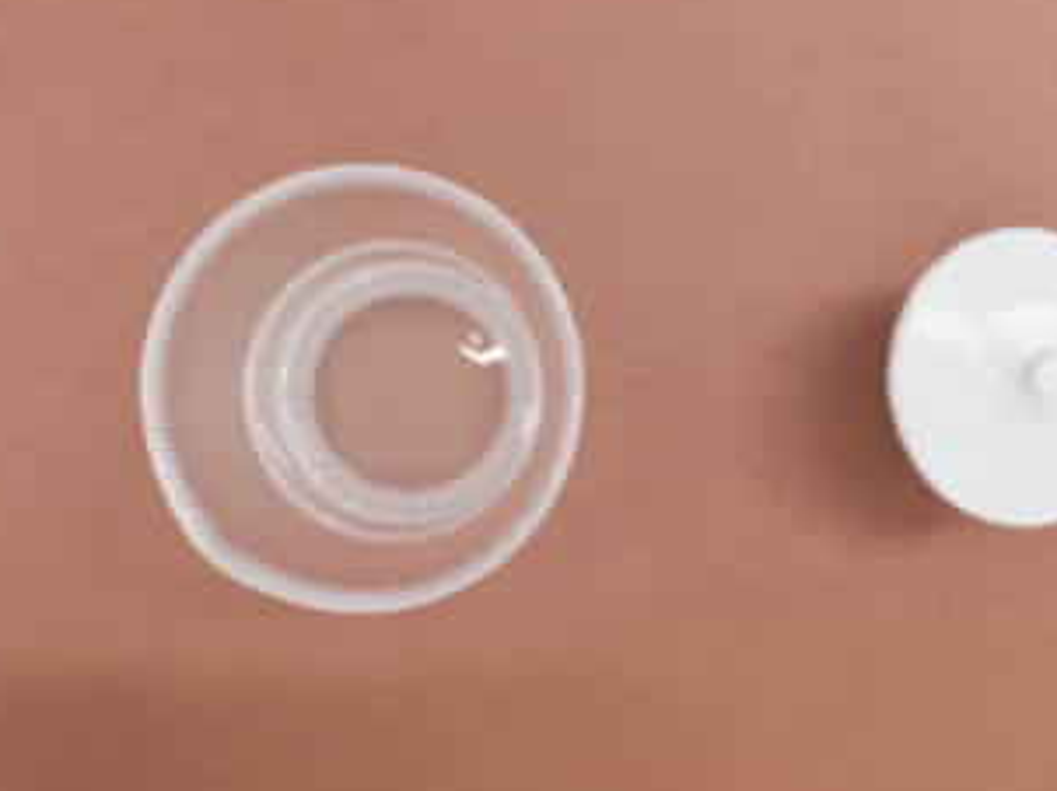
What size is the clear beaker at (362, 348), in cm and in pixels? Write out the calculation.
Actual size ≈ 5.8 cm
Opposite edges: (362, 164), (362, 611)
Apparent size = 611 - 164 = 447 px
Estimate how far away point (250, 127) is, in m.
0.214
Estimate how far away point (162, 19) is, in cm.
21.4
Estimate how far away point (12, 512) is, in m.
0.214
